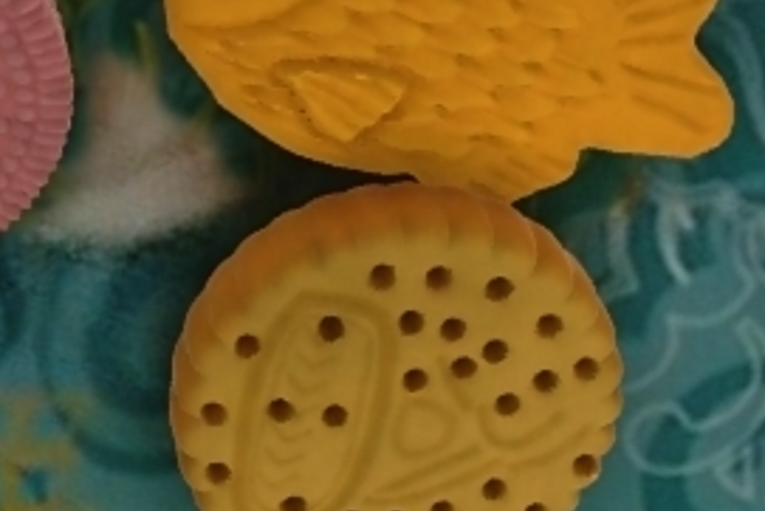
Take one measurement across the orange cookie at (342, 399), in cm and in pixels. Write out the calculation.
Physical size ~ 4.7 cm
Opposite edges: (175, 435), (614, 341)
Apparent size = sqrt((614 - 175)**2 + (435 - 341)**2) = 449 px
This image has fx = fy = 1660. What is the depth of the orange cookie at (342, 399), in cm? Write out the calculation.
Distance = focal length * physical size / apparent size = 1660 * 4.7 / 449 = 17.4 cm
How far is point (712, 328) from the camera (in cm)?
19.5
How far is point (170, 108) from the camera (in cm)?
17.6
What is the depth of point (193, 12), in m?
0.159
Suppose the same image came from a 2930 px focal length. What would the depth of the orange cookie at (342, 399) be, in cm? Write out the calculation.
Distance = focal length * physical size / apparent size = 2930 * 4.7 / 449 = 30.7 cm
